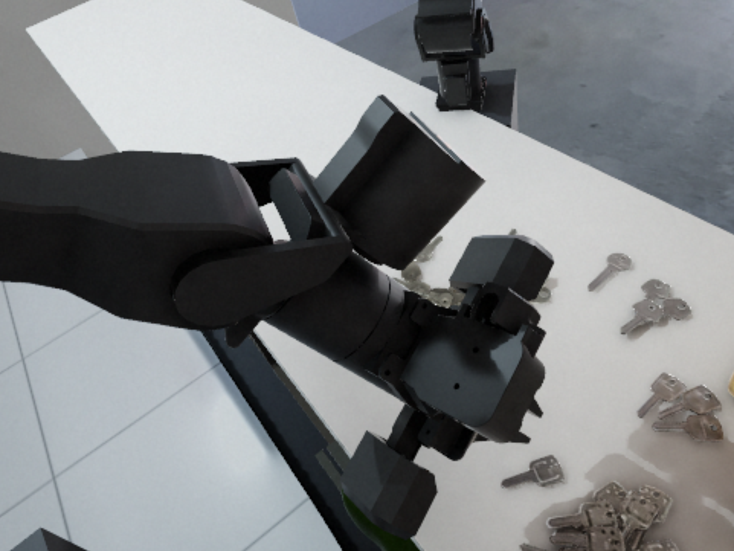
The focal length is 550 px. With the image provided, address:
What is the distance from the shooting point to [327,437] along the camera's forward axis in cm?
150.1

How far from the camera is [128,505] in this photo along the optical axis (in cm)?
142.5

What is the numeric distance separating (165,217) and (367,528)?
511 millimetres

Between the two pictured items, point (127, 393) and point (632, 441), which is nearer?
point (632, 441)

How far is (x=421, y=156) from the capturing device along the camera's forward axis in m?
0.241

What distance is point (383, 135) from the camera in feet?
0.783

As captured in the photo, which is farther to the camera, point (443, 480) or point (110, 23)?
point (110, 23)

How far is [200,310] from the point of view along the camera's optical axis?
225 mm

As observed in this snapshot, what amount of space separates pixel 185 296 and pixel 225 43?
1005 mm

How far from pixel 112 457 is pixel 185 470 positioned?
0.799 ft

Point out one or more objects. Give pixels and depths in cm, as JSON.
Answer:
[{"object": "single square head key", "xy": [544, 473], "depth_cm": 39.6}]

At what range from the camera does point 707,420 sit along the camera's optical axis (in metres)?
0.394

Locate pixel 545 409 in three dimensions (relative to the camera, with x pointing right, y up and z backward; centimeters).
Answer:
(14.3, -10.8, -43.2)

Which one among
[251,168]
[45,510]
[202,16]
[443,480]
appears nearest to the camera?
[251,168]

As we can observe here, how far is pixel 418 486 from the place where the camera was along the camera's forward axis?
0.966 ft

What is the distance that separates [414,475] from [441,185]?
0.157 meters

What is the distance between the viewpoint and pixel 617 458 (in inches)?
15.50

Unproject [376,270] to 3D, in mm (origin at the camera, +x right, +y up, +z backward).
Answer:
(5, 2, -292)
